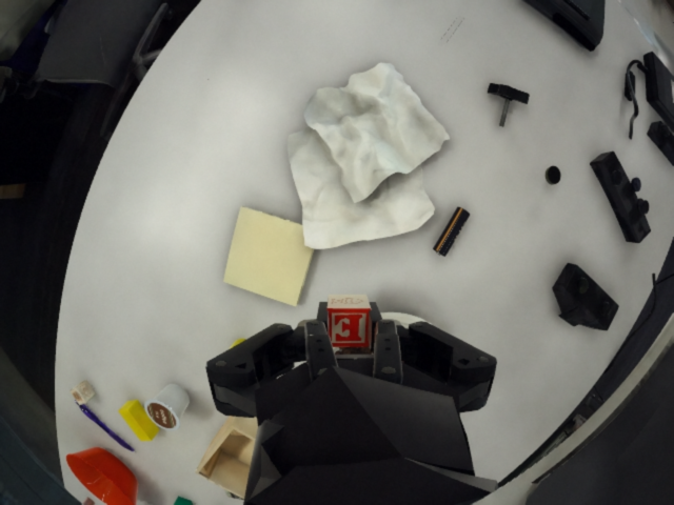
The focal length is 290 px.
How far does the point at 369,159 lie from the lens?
0.249 metres

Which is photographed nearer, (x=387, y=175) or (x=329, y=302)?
(x=329, y=302)

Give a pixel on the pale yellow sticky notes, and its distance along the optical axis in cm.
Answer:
(271, 260), 26.9 cm

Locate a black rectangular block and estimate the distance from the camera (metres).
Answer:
(634,228), 0.236 metres

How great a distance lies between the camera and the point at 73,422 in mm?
352

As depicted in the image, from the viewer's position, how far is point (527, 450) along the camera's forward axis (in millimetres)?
326

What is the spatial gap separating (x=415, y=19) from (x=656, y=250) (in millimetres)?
487

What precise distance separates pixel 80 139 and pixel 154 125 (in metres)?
1.381

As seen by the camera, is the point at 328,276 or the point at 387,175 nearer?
the point at 387,175

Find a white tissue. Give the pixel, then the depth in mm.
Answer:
[383,206], 258 mm

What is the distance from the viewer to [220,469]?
0.967ft

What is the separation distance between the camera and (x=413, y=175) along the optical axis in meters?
0.264

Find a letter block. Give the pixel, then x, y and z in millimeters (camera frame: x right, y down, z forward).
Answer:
(84, 391), at (-401, 222, 308)

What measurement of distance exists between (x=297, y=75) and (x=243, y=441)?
1.434 feet

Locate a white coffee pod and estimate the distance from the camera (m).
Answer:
(175, 404), 0.281 m

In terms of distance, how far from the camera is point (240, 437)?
319 mm

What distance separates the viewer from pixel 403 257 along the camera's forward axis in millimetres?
278

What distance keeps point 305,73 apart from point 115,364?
0.444 meters

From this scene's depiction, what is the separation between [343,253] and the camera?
27.8 centimetres

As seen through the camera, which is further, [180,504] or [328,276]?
[180,504]

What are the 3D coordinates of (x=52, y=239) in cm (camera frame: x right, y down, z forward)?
(-158.9, -7.3, 109.3)

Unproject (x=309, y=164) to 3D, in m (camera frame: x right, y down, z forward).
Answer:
(-0.025, -0.080, 0.259)
